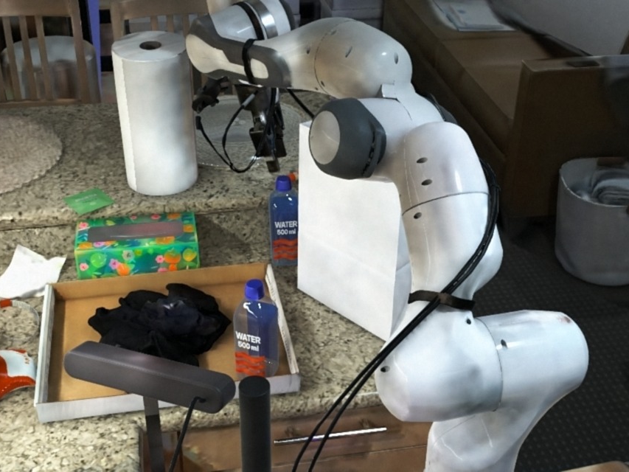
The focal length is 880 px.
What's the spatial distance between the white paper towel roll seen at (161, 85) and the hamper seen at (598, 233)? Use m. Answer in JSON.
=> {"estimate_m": 1.94}
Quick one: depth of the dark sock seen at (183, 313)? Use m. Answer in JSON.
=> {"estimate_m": 1.49}
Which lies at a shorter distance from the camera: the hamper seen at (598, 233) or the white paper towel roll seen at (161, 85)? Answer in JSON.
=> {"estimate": "white paper towel roll"}
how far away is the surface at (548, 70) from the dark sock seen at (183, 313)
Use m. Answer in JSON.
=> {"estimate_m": 2.02}
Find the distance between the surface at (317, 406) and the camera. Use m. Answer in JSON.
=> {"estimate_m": 1.42}
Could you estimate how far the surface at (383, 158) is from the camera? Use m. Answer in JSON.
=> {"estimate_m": 1.09}
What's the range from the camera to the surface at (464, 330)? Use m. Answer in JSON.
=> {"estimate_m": 0.98}
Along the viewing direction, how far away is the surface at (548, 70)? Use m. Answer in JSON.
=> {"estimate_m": 3.06}
